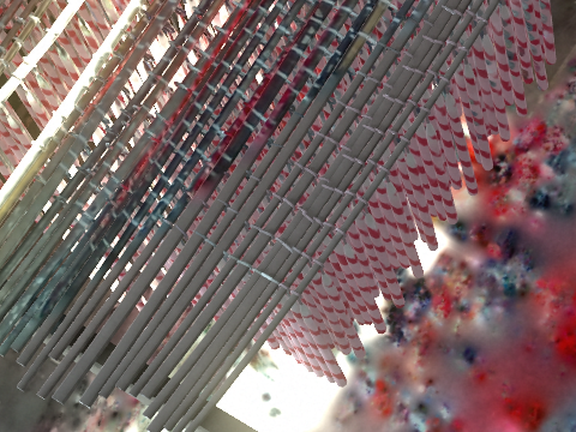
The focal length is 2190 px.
pixel [12, 78] z-depth	247 centimeters
viewer distance to pixel [473, 36]	239 centimeters
pixel [385, 264] camera range	251 centimeters
